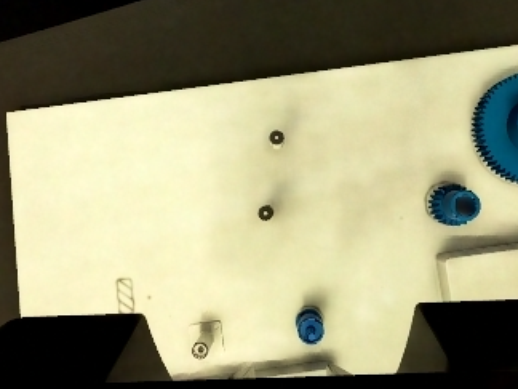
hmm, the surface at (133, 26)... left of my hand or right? left
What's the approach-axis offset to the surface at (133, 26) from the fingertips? 135 mm
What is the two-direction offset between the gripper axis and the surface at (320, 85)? right 19 mm, then up 95 mm
